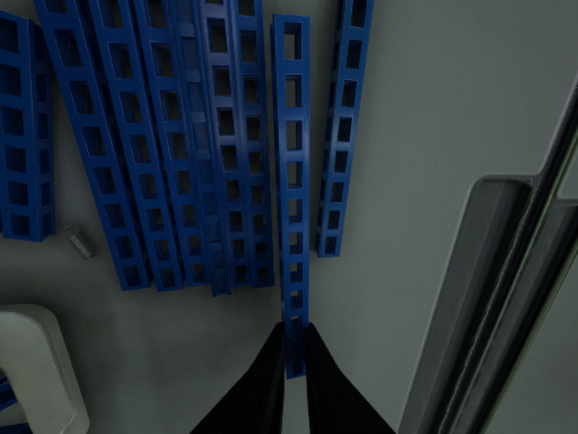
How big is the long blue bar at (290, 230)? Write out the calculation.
Actual span ~ 12.6 cm
Edge pixels: (290, 14), (290, 378)
Apparent span = 378 - 14 = 364 px
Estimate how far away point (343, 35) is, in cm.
7.5
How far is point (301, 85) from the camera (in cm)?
6.5
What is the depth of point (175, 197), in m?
0.081
